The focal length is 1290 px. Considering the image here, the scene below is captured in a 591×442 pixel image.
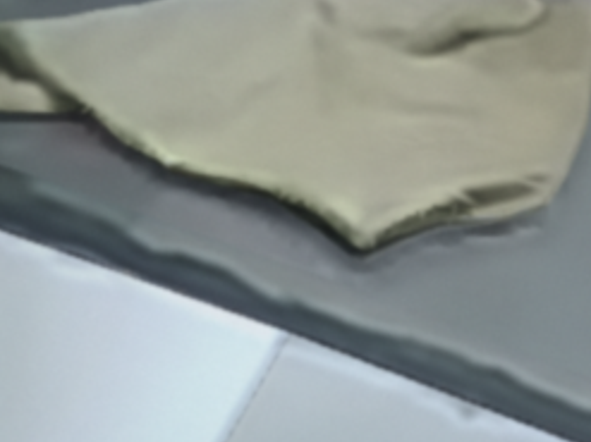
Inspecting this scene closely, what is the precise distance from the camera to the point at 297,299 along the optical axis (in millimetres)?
697

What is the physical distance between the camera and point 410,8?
2.933 ft

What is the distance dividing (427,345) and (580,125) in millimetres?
237

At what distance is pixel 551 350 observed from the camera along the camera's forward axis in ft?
2.302

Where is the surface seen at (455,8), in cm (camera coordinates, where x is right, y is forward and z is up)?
(11.4, 92.5, 15.2)

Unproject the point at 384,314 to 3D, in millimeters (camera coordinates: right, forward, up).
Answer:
(48, 699, -51)

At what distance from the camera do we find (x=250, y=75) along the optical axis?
0.821 metres

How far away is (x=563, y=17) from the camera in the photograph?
0.960 metres

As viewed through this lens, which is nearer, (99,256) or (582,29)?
(99,256)

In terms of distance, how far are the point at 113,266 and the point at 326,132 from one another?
0.559 feet

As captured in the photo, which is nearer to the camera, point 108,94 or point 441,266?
point 441,266

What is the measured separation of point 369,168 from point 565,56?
22.4 centimetres

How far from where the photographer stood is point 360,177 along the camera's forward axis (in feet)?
2.469

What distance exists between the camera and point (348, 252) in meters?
0.726

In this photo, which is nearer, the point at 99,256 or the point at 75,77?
the point at 99,256

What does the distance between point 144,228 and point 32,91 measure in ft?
0.412

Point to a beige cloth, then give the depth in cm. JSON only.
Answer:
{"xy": [477, 115], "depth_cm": 84.0}

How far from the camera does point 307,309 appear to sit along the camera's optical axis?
693 millimetres
